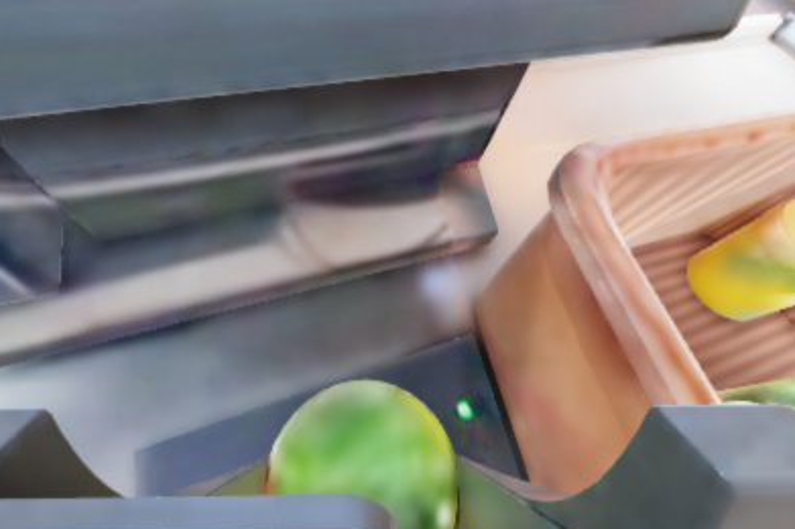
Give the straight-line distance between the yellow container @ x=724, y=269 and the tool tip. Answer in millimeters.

approximately 317 mm

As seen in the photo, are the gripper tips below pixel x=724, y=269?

yes

